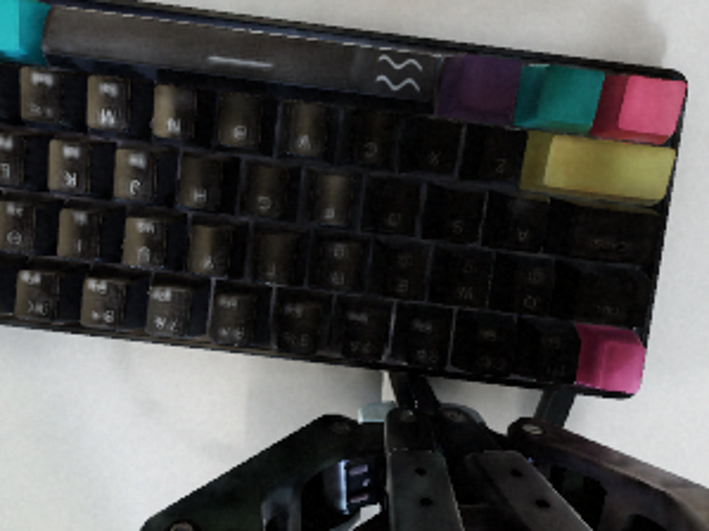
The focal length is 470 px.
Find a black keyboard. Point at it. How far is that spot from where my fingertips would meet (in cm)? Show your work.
Where the fingertips would meet: pixel (399, 388), depth ≈ 17.0 cm
Black keyboard: pixel (366, 171), depth ≈ 14.9 cm
Ahead = object depth - fingertip depth = 14.9 - 17.0 = -2.1 cm
Right of the fingertips ≈ -1.4 cm
Down from the fingertips ≈ -7.3 cm
Straight-line distance = √(ahead² + right² + down²) = √((-2.1)² + (-1.4)² + (-7.3)²) = 7.7 cm
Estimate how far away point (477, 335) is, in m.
0.136
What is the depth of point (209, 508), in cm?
8.8
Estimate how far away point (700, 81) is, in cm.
16.2
